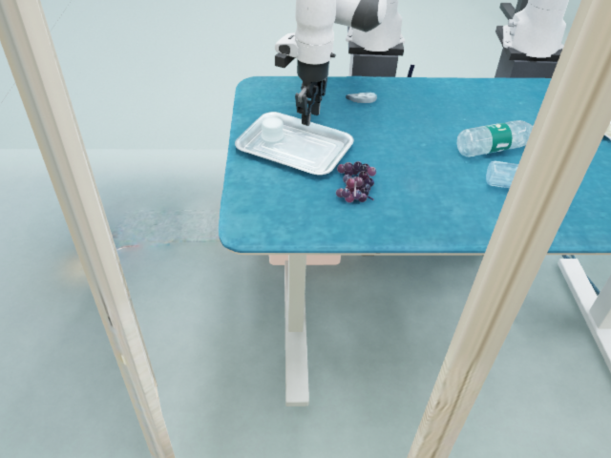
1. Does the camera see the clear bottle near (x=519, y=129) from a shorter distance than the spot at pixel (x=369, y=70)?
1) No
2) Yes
2)
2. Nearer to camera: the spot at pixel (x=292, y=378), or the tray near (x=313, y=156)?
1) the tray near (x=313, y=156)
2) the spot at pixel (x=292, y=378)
1)
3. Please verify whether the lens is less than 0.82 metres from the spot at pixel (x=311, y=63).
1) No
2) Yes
1)
